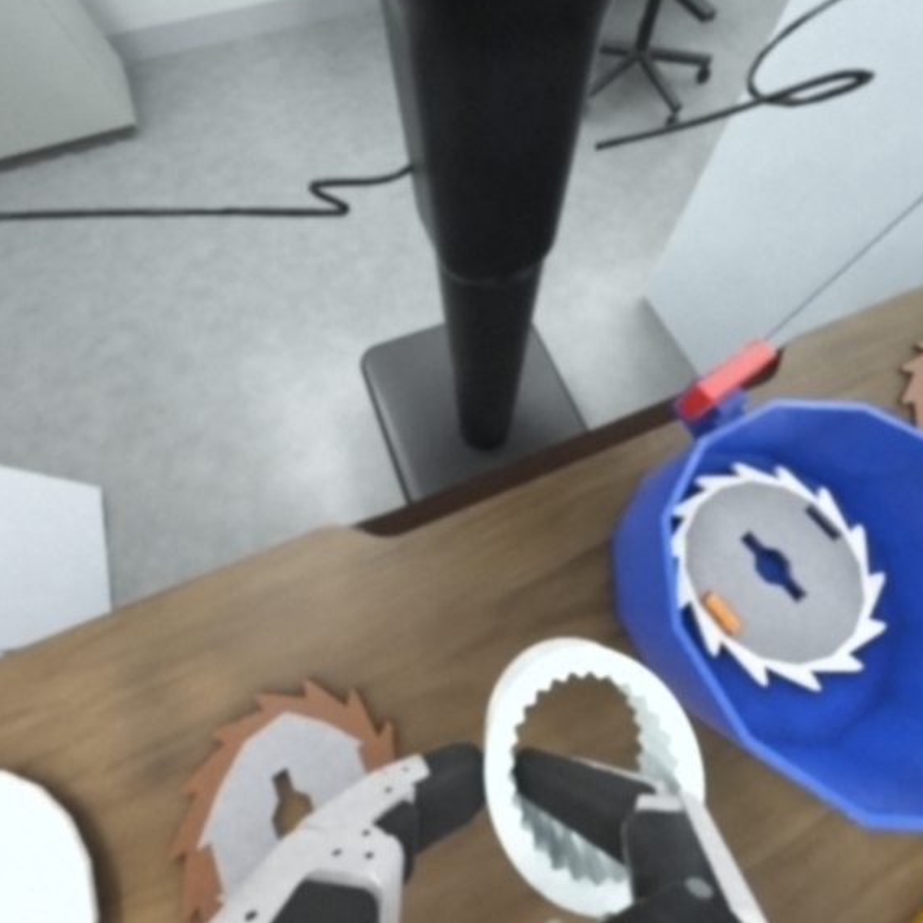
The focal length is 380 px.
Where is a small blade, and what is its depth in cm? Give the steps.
Pixel: (842, 574)
Edges: (774, 467), (781, 674)
Apparent size = sqrt((781 - 774)^2 + (674 - 467)^2) = 207 px
Actual size ≈ 12.4 cm
Depth = focal length * actual size / apparent size = 380 * 12.4 / 207 = 22.8 cm
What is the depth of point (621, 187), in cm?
144.0
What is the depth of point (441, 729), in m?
0.224
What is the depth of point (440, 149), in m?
0.259
